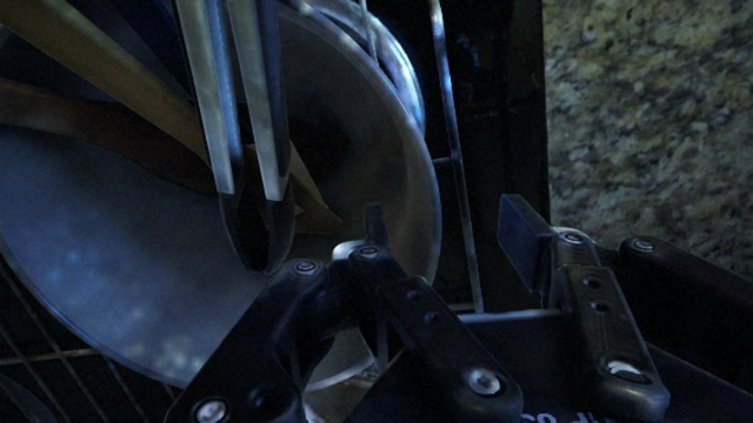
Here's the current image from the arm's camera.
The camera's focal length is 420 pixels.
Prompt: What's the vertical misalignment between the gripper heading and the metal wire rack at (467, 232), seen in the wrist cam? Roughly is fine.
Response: 3 inches down

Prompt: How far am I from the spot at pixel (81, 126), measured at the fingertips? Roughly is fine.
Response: 6 inches

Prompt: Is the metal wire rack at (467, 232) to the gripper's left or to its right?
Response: right

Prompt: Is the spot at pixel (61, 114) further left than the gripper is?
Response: yes

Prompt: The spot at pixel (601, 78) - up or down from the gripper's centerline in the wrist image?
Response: up

